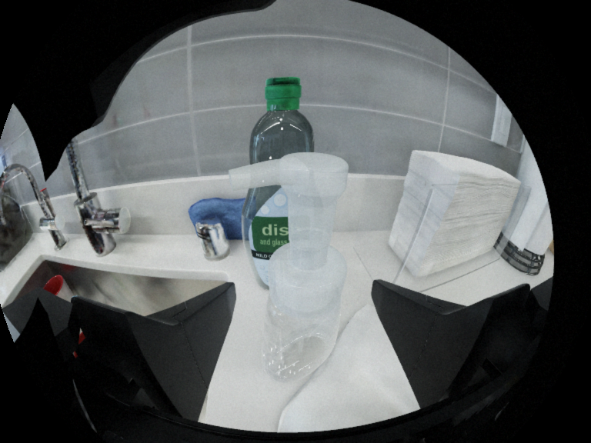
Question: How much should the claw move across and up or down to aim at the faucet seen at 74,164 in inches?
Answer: left: 14.1 inches, then up: 4.4 inches

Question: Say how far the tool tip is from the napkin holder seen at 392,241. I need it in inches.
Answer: approximately 5.9 inches

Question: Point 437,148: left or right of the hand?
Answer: right

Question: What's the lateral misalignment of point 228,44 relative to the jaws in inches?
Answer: left: 3.6 inches

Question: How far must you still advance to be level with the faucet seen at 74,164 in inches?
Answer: approximately 4.7 inches

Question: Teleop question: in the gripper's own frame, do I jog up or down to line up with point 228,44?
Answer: up

